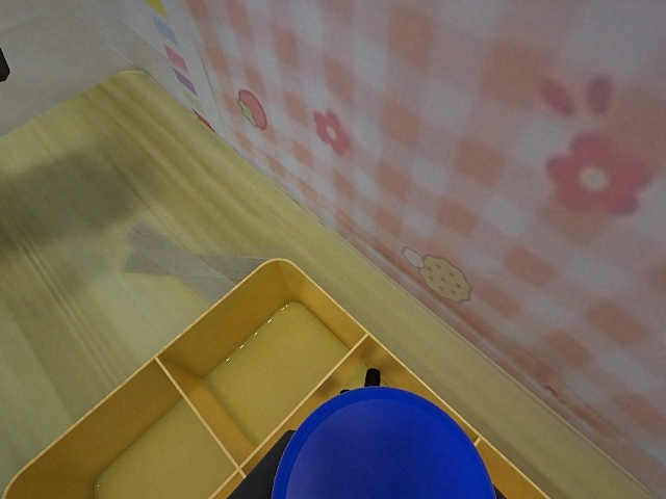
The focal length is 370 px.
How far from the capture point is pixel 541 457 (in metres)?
0.269

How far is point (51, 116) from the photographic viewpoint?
479 millimetres

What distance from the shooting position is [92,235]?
38.6cm

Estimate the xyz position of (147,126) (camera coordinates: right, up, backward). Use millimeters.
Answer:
(-229, 152, -461)

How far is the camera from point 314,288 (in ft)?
0.858

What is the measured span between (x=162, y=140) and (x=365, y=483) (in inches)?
18.53

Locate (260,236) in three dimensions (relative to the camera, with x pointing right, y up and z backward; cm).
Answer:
(-7.2, 1.3, -37.4)

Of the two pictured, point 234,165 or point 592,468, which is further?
point 234,165

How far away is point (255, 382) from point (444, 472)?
0.871 feet

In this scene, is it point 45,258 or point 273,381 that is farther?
point 45,258

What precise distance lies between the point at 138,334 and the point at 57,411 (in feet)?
0.267

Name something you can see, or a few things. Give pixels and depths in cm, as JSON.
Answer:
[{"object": "clear plastic ruler", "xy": [238, 267], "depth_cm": 35.3}]

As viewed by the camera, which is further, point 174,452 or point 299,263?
point 299,263

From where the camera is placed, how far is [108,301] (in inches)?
13.73

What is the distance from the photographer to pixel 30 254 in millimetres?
379

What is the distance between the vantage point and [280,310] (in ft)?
1.089

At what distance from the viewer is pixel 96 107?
0.483 meters
